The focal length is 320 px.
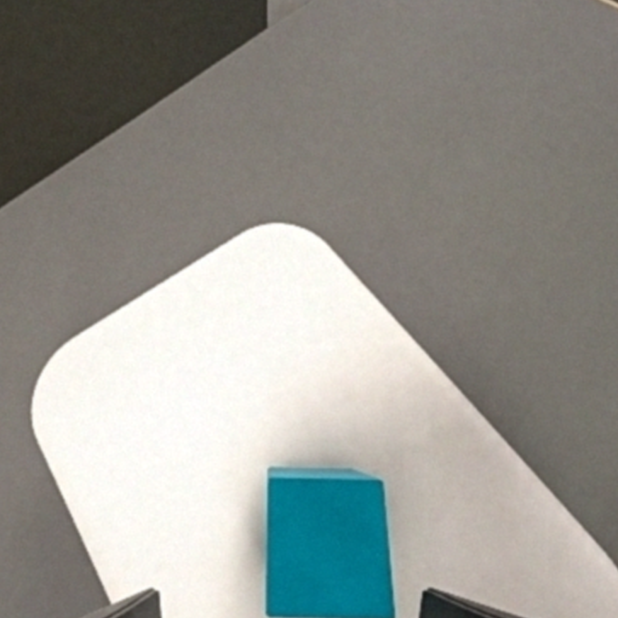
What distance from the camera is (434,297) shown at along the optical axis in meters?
0.292

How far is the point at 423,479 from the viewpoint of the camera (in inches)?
5.81

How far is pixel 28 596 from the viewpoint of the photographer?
164 mm

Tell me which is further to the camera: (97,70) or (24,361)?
(97,70)

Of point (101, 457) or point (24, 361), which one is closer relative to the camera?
point (101, 457)

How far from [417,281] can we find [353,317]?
5.52 inches

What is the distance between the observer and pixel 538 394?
27.0 cm

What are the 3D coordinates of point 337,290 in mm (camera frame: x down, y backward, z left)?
(-6, -180, -11)

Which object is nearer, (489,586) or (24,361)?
(489,586)

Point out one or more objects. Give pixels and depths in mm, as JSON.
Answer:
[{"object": "blue cube", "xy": [303, 504], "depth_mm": 101}]

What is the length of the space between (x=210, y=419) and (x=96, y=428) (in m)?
0.055

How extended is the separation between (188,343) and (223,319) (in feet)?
0.074

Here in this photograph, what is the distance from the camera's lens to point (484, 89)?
1.313 ft

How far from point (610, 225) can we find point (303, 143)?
290mm

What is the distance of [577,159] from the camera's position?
373 millimetres

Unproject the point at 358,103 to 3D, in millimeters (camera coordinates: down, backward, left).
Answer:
(-209, -374, -40)

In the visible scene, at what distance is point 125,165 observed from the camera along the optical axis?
1.011 ft

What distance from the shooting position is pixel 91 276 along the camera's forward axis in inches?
10.14
